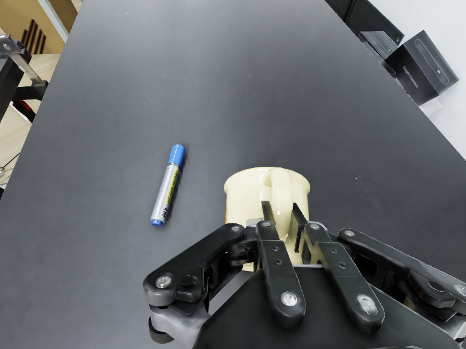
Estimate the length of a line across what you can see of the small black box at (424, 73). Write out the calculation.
True span ≈ 20.0 cm
Edges: (403, 43), (439, 95)
Apparent span = sqrt((439 - 403)^2 + (95 - 43)^2) = 63 px
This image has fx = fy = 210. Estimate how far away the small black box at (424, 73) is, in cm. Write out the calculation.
Distance = focal length * true span / apparent span = 210 * 20.0 / 63 = 66.7 cm
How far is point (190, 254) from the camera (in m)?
0.094
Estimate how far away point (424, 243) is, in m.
0.273
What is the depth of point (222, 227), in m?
0.118
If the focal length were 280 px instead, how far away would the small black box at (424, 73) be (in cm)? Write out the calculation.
Distance = focal length * true span / apparent span = 280 * 20.0 / 63 = 88.9 cm
